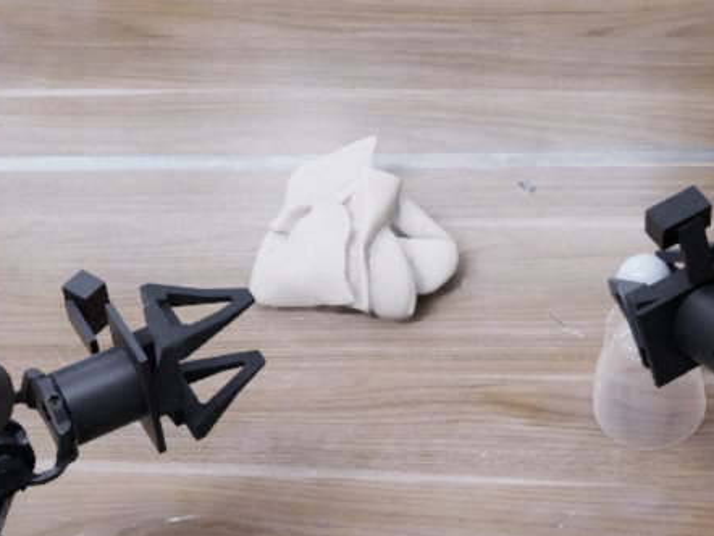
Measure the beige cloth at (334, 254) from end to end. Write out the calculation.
Real size ~ 15.6 cm
Endpoints: (266, 304), (410, 200)
Size in pixels = sqrt((410 - 266)**2 + (304 - 200)**2) = 178 px
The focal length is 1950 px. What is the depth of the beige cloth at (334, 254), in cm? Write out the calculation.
Depth = focal length * real size / size in pixels = 1950 * 15.6 / 178 = 170.9 cm
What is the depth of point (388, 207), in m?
1.703
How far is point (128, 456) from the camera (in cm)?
162.0
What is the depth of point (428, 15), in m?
1.968
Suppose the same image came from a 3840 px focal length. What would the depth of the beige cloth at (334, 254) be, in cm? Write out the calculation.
Depth = focal length * real size / size in pixels = 3840 * 15.6 / 178 = 336.5 cm
